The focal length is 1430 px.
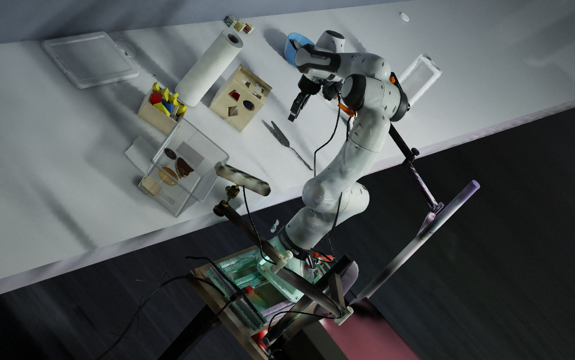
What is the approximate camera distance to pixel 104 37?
4751 millimetres

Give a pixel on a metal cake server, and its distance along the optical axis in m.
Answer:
(279, 132), 5.060 m

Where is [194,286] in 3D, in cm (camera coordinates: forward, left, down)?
(439.8, 28.5, 32.4)

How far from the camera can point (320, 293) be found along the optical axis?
13.194ft

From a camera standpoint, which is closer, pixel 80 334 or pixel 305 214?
pixel 305 214

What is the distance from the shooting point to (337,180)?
436.5 centimetres

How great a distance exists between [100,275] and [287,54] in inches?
45.18

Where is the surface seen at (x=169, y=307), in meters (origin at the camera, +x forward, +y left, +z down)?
(5.826, 0.478, 0.519)

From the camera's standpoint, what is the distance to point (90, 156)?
13.936ft

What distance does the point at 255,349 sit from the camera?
4.323 meters

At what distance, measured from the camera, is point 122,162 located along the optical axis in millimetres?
4330

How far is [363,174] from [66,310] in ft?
5.127

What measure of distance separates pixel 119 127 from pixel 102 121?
6.2cm

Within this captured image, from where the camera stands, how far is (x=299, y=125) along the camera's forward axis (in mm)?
5224

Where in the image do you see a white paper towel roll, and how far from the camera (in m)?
(210, 72), 4.740 m

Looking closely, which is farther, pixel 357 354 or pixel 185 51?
pixel 185 51

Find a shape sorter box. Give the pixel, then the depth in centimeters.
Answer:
[224,99], 486.3 centimeters

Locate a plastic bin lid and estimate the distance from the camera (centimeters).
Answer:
(99, 72), 458.4 centimeters

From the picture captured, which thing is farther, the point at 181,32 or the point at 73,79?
the point at 181,32

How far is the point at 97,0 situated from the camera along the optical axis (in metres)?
4.565

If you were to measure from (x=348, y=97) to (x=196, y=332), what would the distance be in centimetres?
98.3
